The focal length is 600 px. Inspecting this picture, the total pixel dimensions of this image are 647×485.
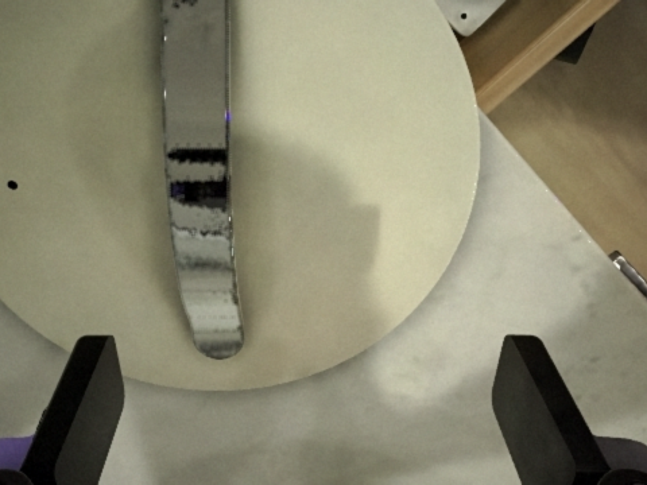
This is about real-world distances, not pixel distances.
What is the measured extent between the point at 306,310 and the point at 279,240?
0.123 feet

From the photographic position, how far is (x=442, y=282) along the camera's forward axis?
278 millimetres

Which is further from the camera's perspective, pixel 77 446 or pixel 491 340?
pixel 491 340

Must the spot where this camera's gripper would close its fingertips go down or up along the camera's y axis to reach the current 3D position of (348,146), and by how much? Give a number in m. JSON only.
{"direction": "up", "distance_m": 0.057}

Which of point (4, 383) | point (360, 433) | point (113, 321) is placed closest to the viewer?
point (113, 321)

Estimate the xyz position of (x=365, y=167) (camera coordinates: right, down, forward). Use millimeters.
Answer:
(16, -29, 231)

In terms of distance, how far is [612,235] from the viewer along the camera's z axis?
4.590 ft

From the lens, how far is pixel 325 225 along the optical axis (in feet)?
0.80

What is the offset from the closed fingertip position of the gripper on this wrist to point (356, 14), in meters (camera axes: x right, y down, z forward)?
(0.014, -0.098, 0.057)

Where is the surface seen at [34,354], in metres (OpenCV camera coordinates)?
(-0.139, 0.054, 0.281)

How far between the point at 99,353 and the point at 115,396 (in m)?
0.01

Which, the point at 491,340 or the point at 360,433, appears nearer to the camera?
the point at 491,340

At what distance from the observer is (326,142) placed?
0.23 metres

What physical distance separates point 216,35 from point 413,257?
4.71 inches

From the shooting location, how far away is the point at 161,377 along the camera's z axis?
276mm

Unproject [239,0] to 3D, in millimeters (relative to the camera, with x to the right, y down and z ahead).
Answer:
(-28, -80, 198)

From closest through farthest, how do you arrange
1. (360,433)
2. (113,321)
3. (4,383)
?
(113,321) < (4,383) < (360,433)

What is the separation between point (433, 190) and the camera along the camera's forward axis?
239 mm

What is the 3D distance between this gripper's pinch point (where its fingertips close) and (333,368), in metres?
0.16

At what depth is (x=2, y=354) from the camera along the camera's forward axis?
0.917ft

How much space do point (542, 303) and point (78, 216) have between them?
0.21 meters

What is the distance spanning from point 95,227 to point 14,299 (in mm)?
53

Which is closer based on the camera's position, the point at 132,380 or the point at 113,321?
the point at 113,321

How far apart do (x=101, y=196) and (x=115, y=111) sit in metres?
0.04

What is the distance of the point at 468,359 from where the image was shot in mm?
303

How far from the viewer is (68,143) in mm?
217

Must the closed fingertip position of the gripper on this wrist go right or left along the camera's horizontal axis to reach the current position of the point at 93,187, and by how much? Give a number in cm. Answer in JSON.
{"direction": "left", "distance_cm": 8.5}
